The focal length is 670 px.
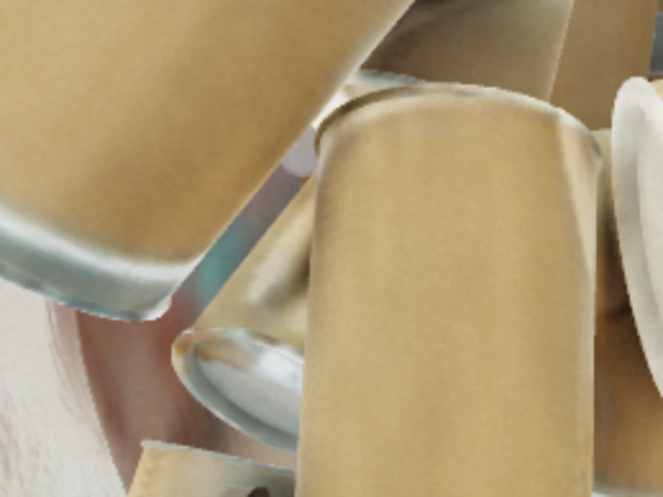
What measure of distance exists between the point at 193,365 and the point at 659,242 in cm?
14.1

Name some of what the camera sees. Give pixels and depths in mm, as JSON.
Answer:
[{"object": "coin tube", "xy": [487, 272], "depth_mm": 123}]

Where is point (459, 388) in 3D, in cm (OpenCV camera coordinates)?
(2.2, 2.5, 11.7)

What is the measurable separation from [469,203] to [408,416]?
0.041 metres

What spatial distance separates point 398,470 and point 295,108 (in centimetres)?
7.2

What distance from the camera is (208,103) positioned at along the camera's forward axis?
13.2 cm

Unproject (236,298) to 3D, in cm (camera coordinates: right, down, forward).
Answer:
(-2.4, 1.5, 19.7)

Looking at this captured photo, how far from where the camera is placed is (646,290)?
0.146m

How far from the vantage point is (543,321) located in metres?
0.123

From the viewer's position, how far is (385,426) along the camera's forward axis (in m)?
0.119

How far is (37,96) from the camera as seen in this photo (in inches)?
4.98

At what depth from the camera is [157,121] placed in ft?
0.426

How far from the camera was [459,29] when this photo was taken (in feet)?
0.551

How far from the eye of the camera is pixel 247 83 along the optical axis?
13.3 cm

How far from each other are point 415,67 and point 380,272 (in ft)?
0.197
